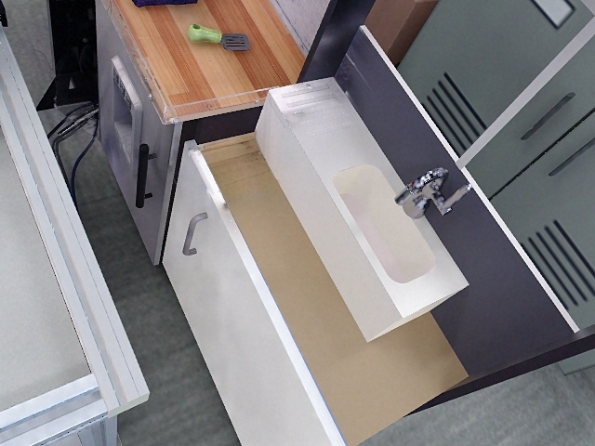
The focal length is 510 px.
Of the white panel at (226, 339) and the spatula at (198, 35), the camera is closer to the spatula.
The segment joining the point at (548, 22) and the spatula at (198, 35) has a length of 28 inches.
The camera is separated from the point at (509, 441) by 45 inches.
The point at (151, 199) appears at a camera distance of 36 inches.
